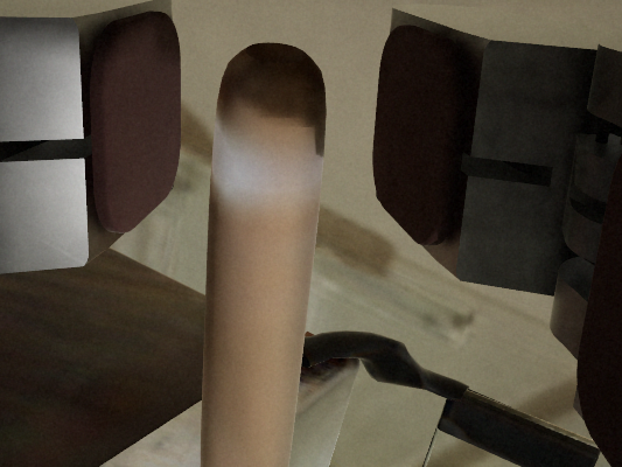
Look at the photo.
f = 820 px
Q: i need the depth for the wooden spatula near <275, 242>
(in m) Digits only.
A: 0.144
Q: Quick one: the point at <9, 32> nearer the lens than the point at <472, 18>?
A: yes
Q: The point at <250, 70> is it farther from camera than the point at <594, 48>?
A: yes
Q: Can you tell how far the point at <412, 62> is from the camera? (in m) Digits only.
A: 0.120
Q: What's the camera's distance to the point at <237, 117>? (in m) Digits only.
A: 0.133
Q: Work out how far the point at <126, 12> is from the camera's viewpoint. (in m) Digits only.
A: 0.116
